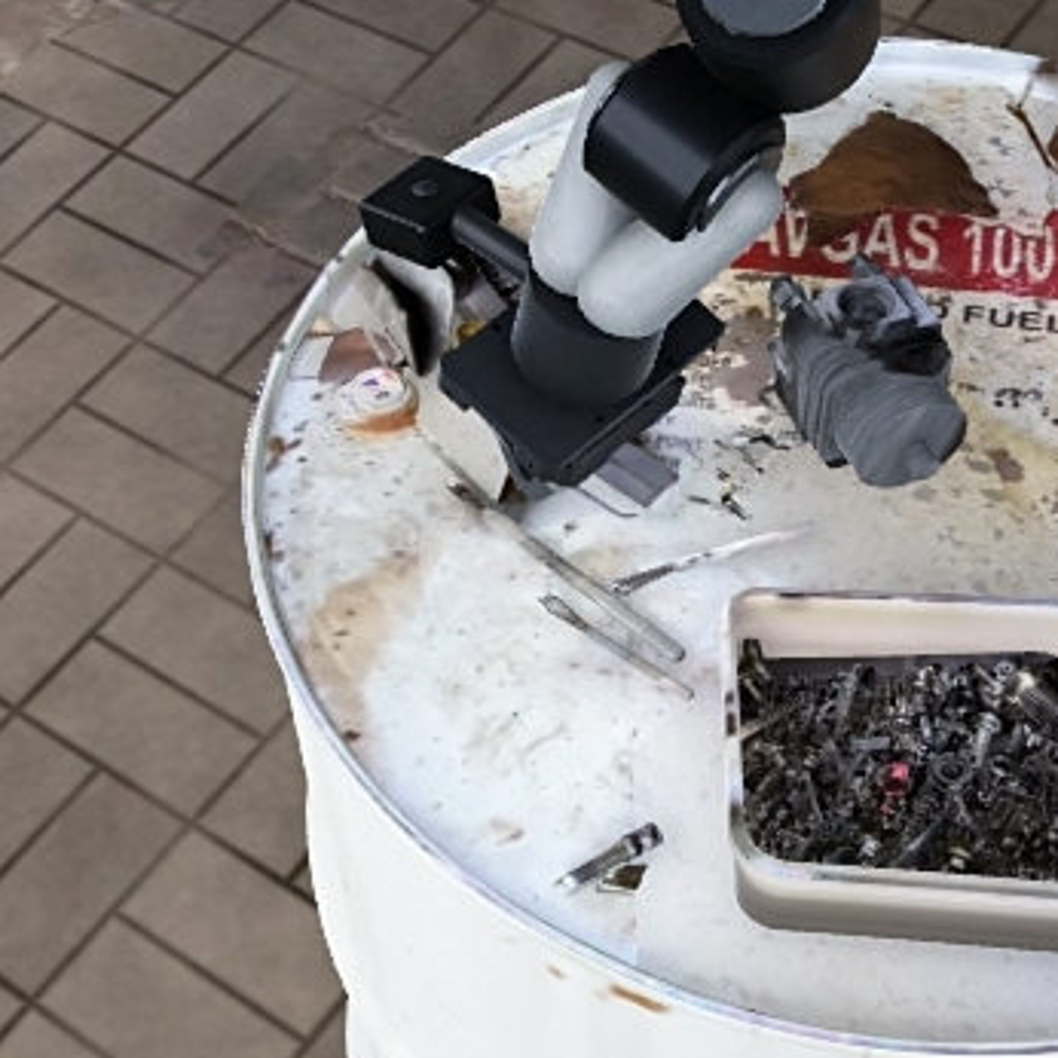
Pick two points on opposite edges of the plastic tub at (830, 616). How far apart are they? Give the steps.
True size ≈ 14.3 cm
Edge pixels: (917, 941), (930, 593)
Size in pixels = √((930 − 917)² + (941 − 593)²) = 348 px
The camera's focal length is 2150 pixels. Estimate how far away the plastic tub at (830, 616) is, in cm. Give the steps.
Distance from the camera = focal length × true size / size in pixels = 2150 × 14.3 / 348 = 88.3 cm
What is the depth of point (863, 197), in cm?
108.1
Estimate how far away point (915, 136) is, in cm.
110.8
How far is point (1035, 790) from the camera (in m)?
0.86
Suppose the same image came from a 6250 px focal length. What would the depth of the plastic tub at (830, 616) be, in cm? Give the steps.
Distance from the camera = focal length × true size / size in pixels = 6250 × 14.3 / 348 = 256.8 cm
